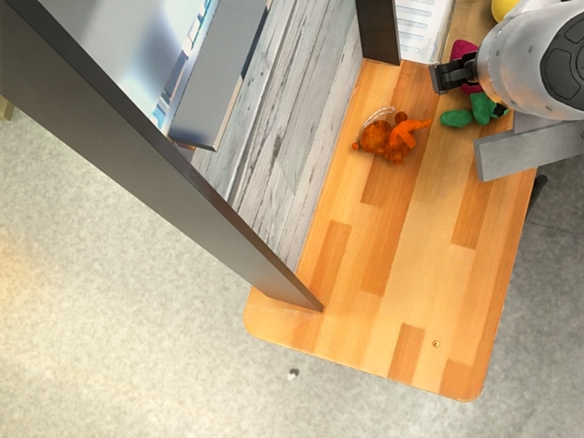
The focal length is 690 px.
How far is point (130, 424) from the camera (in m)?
1.411
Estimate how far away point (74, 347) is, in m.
1.472
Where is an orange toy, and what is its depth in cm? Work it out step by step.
Position in the image: (402, 136)
Edge pixels: (365, 121), (415, 143)
Apparent size = √((415 − 365)² + (143 − 121)²) = 55 px
Physical size ≈ 7.0 cm
Depth = focal length × physical size ÷ apparent size = 690 × 7.0 ÷ 55 = 87.8 cm
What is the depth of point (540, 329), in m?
1.339
